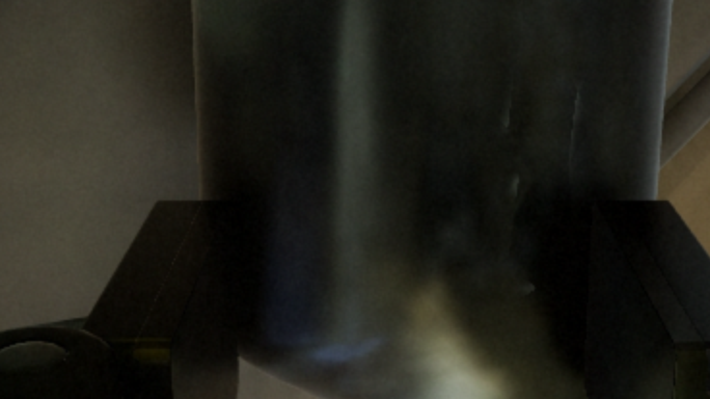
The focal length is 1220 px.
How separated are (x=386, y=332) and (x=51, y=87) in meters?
0.05

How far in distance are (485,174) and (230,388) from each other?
34 millimetres

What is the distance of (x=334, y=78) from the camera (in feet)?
0.38

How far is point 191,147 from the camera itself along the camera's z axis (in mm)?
154

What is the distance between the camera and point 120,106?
5.80 inches

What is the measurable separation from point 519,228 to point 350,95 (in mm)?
22

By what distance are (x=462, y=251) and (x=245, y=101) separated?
0.03m

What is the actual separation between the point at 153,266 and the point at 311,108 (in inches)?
0.87

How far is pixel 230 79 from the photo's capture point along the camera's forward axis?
0.12m

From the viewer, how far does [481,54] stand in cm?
11.5

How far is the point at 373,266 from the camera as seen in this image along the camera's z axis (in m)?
0.12

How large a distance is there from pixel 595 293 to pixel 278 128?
0.04 m

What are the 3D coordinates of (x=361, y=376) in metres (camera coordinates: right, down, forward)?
(0.001, 0.018, 0.126)

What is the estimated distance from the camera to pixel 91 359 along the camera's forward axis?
0.271 ft

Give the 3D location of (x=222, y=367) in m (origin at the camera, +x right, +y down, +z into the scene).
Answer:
(-0.013, 0.016, 0.119)

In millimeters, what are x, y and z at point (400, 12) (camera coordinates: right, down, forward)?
(4, -17, 112)

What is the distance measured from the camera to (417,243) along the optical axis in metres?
0.12

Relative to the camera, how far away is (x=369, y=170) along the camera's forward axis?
11.7cm
